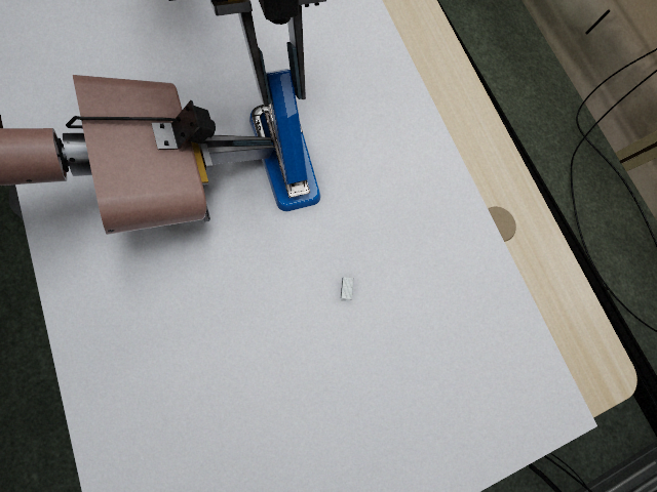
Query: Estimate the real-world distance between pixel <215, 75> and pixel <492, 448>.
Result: 533 millimetres
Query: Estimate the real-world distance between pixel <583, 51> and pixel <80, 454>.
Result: 1792 millimetres
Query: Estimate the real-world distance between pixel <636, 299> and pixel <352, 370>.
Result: 1305 millimetres
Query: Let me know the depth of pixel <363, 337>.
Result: 365 millimetres
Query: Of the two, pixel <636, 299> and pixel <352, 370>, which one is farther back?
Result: Pixel <636, 299>
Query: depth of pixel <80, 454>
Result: 308 millimetres
